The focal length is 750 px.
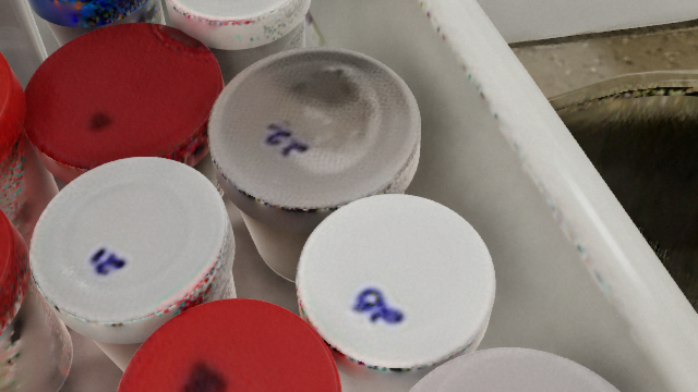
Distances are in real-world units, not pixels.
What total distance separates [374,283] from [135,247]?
5.1 cm

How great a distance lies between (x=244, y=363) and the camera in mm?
145

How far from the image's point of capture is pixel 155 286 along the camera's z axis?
15.4 cm

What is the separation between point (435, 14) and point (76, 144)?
3.82 inches

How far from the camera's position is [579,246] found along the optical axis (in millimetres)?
154

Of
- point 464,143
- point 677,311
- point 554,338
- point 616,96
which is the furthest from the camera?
point 616,96

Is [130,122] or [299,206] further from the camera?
[130,122]

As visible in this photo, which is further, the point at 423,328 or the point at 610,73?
the point at 610,73

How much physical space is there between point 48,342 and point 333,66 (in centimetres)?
10.0

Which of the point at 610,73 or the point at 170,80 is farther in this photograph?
the point at 610,73

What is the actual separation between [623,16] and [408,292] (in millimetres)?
171

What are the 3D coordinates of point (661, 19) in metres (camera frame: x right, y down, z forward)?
(0.114, -0.065, 0.275)

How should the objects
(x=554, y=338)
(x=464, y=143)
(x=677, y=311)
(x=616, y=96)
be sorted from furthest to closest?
1. (x=616, y=96)
2. (x=464, y=143)
3. (x=554, y=338)
4. (x=677, y=311)

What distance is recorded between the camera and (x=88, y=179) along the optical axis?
0.559 feet

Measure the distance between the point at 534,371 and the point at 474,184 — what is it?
58mm

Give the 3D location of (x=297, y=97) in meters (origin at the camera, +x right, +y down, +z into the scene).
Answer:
(-0.013, -0.025, 0.191)

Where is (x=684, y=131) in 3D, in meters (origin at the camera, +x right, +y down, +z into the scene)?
(0.123, -0.024, 0.277)

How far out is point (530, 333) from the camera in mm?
177

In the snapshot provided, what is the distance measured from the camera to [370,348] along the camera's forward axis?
0.150 m

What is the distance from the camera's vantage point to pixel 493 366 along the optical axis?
5.69 inches

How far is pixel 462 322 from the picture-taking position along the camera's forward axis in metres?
0.153

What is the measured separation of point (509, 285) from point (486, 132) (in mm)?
38

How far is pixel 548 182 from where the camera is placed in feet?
0.528
